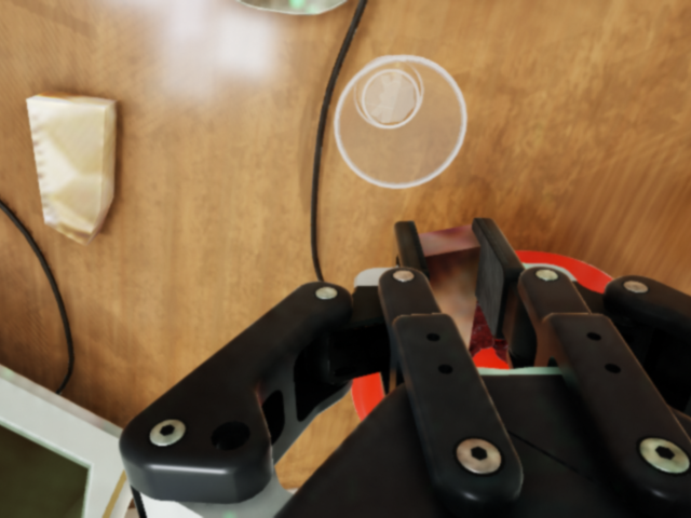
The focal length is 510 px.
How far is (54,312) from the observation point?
29.6cm

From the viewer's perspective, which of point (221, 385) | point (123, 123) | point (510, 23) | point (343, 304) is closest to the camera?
point (221, 385)

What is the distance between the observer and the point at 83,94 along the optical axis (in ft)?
0.778

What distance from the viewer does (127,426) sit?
0.082 metres

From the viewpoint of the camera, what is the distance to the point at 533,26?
223 millimetres

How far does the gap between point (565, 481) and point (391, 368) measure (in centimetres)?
4.1

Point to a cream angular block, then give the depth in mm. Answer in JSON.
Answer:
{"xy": [70, 160], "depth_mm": 233}

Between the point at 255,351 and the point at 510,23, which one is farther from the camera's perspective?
the point at 510,23

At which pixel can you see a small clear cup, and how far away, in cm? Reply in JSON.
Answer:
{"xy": [393, 134], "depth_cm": 22.6}

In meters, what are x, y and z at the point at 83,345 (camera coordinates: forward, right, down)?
(0.307, -0.156, 0.052)

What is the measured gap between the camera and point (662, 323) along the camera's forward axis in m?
0.108

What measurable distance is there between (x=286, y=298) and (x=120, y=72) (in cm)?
17.4

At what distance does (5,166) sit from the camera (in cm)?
25.4

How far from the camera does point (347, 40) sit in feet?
0.698

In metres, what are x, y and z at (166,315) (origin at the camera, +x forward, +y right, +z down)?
(0.297, -0.103, 0.033)

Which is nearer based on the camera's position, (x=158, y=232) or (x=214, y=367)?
(x=214, y=367)

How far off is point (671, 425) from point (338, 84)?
0.650 ft

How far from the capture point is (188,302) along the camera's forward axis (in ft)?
0.959

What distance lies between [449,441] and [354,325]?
0.047m
